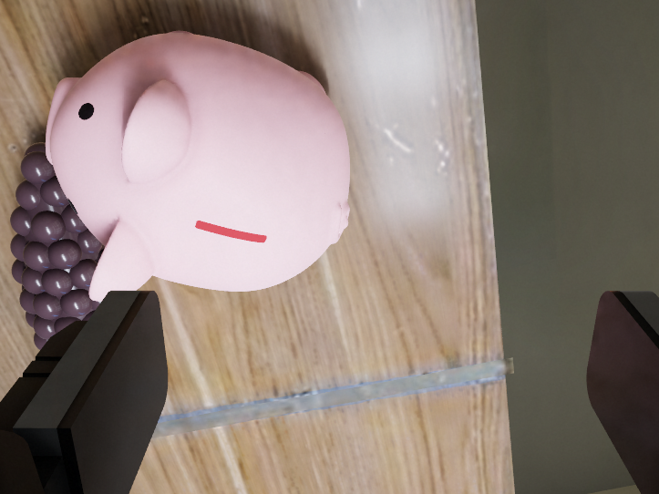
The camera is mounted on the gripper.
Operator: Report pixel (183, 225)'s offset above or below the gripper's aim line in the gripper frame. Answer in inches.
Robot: Down by 2 in.
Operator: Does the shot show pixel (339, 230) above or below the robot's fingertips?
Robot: Above.
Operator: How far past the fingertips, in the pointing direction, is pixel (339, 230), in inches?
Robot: 8 in.
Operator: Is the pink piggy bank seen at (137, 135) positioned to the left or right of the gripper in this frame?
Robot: Left.
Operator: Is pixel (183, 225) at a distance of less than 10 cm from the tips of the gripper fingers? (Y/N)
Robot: N.
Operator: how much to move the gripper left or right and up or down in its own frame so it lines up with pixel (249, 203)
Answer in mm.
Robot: Left by 46 mm / down by 37 mm.
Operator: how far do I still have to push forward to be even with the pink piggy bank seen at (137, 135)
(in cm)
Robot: 15 cm.
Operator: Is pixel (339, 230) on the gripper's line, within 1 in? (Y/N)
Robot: N.
